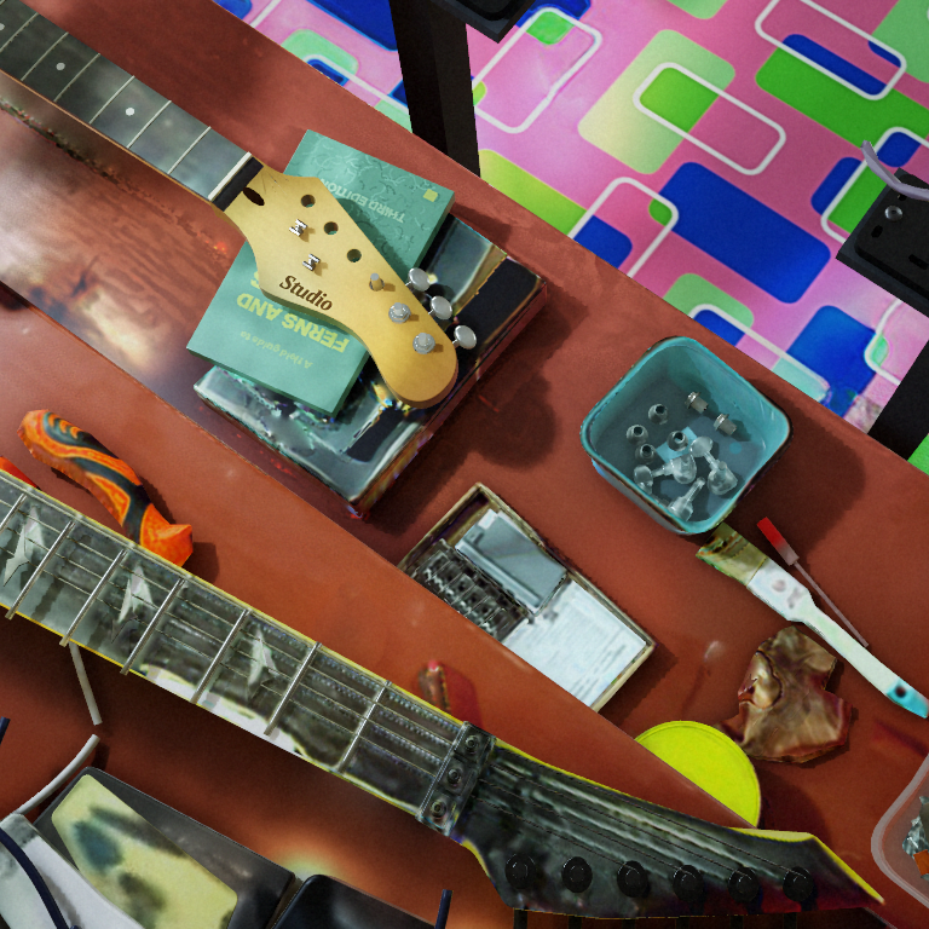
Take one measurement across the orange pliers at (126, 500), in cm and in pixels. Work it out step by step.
True span ≈ 10.2 cm
Opposite edges: (26, 413), (189, 555)
Apparent span = √((189 − 26)² + (555 − 413)²) = 216 px
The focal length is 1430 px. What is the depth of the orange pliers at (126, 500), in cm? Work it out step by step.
Depth = focal length × true span ÷ apparent span = 1430 × 10.2 ÷ 216 = 67.5 cm
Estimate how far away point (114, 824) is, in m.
0.602
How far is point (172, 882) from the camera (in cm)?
59.6
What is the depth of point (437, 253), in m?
0.955
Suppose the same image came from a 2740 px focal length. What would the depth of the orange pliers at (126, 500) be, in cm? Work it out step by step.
Depth = focal length × true span ÷ apparent span = 2740 × 10.2 ÷ 216 = 129.4 cm
